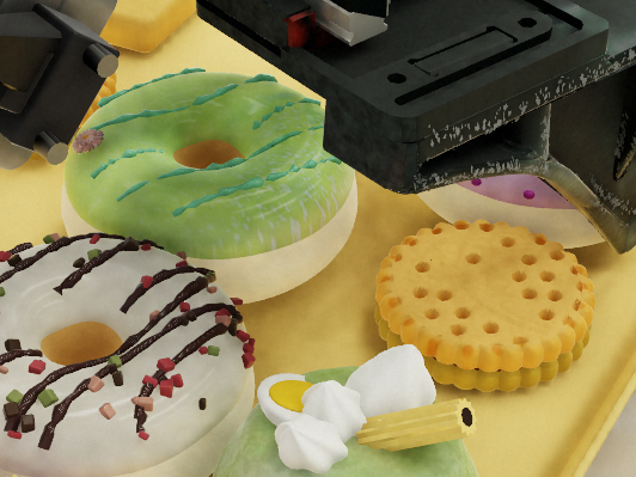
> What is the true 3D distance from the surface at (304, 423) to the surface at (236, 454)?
0.7 in
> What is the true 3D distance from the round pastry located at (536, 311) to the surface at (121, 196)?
3.7 in
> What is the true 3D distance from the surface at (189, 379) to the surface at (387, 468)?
1.8 in
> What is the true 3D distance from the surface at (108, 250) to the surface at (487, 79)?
3.9 in
